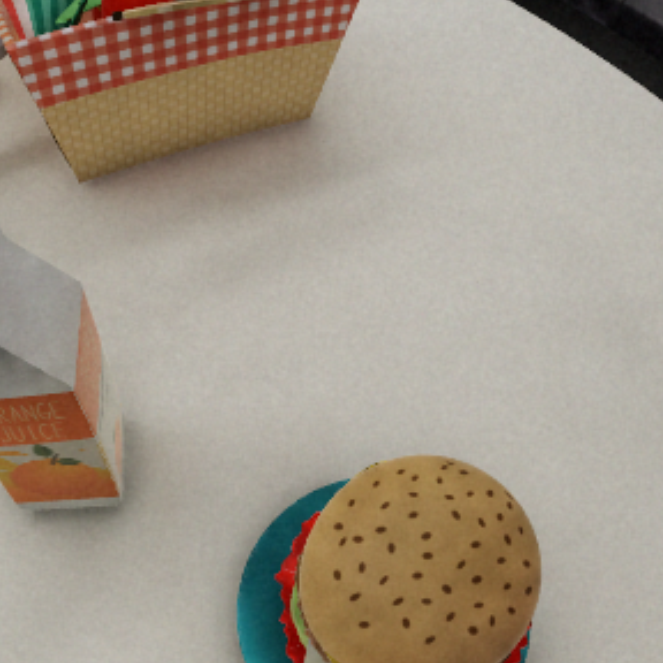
estimated depth of pixel (581, 72) ... 18.9 inches
estimated depth of pixel (14, 159) ... 14.2 inches
estimated depth of the juice carton at (44, 355) ... 6.7 inches
